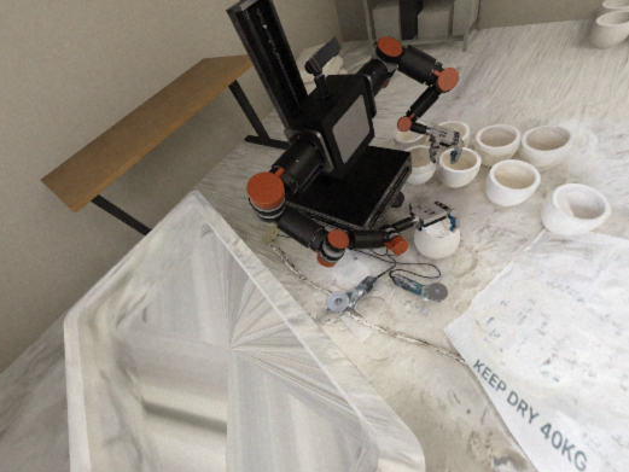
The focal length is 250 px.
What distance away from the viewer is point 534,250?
1115 mm

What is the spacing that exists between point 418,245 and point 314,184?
2.147 ft

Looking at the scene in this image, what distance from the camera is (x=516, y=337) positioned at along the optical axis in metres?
0.96

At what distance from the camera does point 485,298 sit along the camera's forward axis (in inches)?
42.51

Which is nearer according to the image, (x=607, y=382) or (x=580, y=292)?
(x=607, y=382)

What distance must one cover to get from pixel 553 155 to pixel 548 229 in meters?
0.41

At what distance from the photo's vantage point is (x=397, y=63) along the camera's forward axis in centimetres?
114.3

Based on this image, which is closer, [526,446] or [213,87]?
[526,446]

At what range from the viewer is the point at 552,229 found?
1093mm

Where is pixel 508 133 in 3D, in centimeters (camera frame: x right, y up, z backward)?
(115.8, 60.9, -139.9)

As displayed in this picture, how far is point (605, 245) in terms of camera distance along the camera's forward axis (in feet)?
3.33

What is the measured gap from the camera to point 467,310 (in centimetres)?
106.4

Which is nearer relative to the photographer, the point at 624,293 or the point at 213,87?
the point at 624,293

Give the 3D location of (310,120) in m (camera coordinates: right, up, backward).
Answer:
(-0.004, 0.424, -0.939)

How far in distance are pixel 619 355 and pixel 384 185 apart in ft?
3.66

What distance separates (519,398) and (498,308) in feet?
1.13

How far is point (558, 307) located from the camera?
0.96 meters
